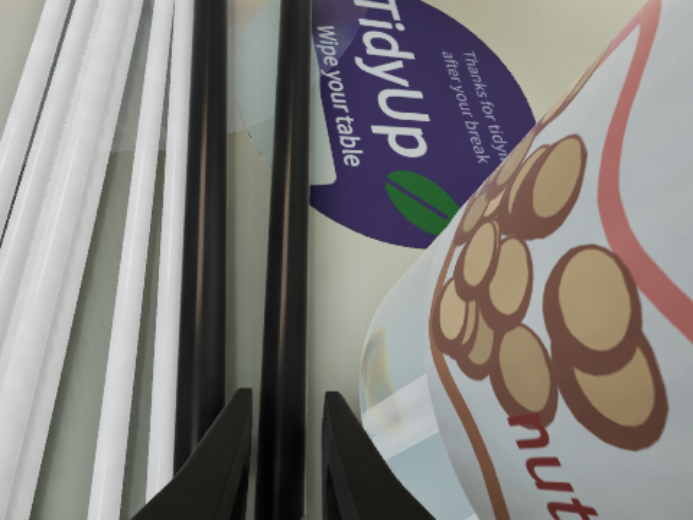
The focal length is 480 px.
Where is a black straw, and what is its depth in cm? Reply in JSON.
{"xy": [293, 201], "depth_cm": 13.2}
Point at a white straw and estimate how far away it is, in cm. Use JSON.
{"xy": [49, 280], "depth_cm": 10.8}
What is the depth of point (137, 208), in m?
0.125
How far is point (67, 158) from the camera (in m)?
0.121
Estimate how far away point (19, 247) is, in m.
0.113
